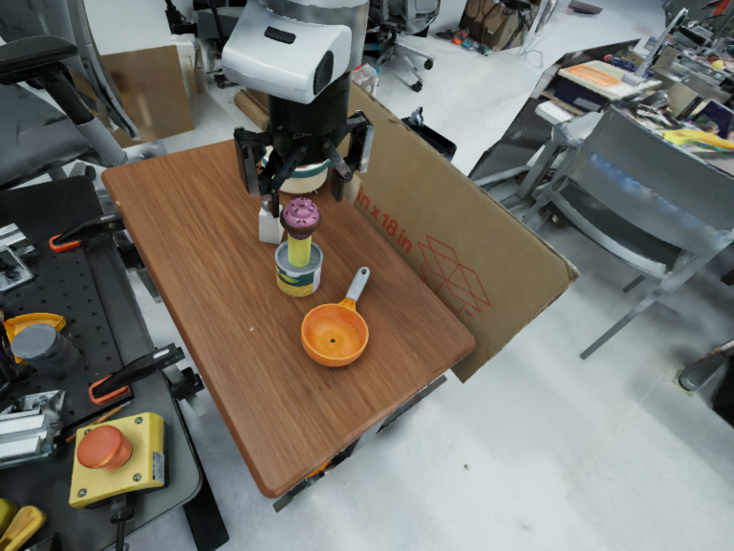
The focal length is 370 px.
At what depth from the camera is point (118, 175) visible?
24.63 inches

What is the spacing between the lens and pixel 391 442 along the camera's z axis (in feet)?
3.80

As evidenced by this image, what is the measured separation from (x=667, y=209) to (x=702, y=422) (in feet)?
3.04

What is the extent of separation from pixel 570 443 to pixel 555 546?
0.32 m

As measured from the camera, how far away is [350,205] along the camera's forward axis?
67.8cm

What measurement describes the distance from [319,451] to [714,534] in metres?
1.50

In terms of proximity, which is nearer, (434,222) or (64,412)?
(64,412)

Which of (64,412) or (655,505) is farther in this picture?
(655,505)

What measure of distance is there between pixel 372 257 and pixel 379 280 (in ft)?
0.16

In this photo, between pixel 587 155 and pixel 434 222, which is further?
pixel 587 155

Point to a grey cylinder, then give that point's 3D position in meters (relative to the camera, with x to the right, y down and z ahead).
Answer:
(51, 347), at (-0.361, 0.082, 0.418)

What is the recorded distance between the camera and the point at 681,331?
1.65 metres

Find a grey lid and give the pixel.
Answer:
(313, 262)

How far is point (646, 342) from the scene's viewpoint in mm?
1575

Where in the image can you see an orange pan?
(339, 339)

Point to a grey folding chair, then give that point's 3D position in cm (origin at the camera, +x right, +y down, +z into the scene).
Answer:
[625,214], at (78.3, -18.4, 110.9)

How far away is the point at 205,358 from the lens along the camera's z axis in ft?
1.52

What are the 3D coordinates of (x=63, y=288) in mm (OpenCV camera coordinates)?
(-436, 19, 526)

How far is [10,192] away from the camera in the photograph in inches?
24.56

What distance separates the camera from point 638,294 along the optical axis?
1746 mm

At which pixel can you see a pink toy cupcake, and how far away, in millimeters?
(293, 213), 430 millimeters

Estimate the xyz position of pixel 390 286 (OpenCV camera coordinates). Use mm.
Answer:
(37, 17, 581)

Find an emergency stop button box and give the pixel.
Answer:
[131, 444]
